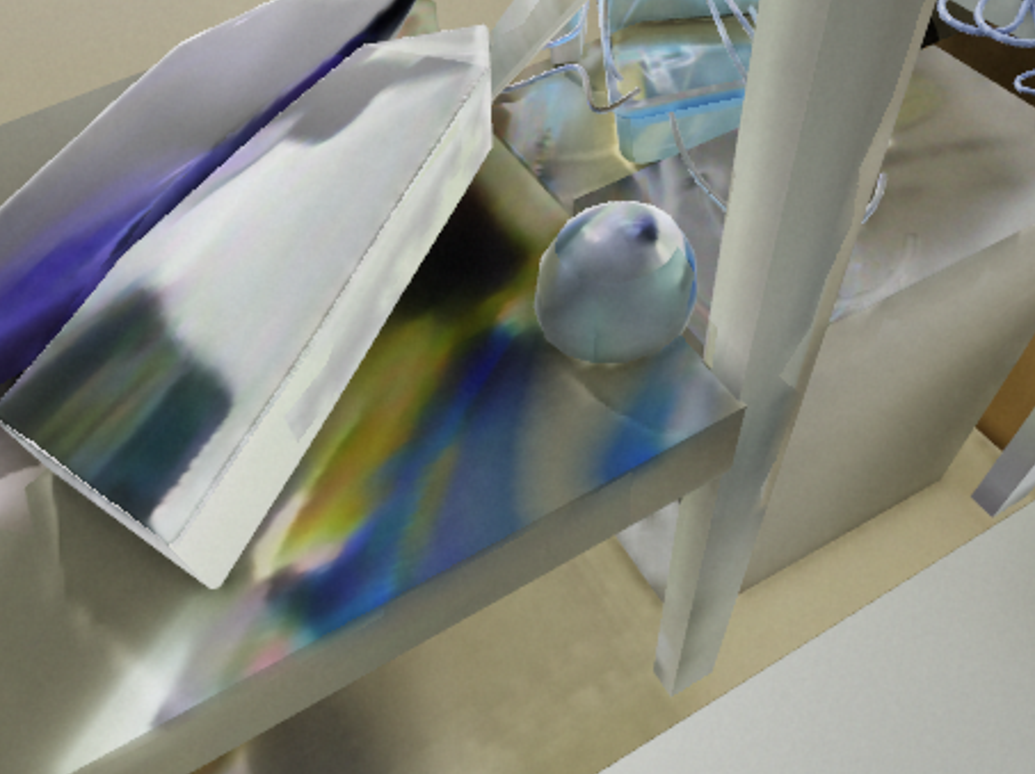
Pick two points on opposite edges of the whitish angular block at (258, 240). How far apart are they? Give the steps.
Physical span ≈ 12.7 cm
Edge pixels: (193, 191), (379, 331)
Apparent span = √((379 − 193)² + (331 − 191)²) = 233 px
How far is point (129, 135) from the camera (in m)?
0.532
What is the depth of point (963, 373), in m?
0.716
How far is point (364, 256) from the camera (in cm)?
40.3
